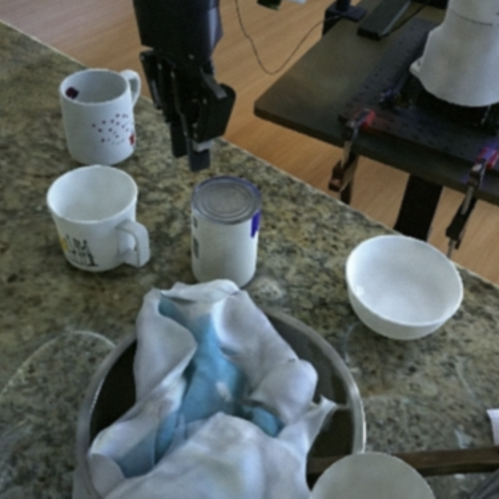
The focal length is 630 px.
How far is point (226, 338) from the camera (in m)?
0.58
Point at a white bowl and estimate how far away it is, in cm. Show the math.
Pixel: (410, 288)
Edges: (359, 244), (441, 325)
Size in pixels = √((441 - 359)² + (325 - 244)²) = 115 px
True size ≈ 12.6 cm
Depth = focal length × true size / size in pixels = 630 × 12.6 / 115 = 69.0 cm
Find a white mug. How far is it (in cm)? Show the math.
Pixel: (87, 208)
Edges: (84, 166), (109, 268)
Size in pixels = √((109 - 84)² + (268 - 166)²) = 105 px
True size ≈ 12.0 cm
Depth = focal length × true size / size in pixels = 630 × 12.0 / 105 = 72.0 cm
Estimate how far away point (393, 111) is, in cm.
109.5
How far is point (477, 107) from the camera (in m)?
1.08
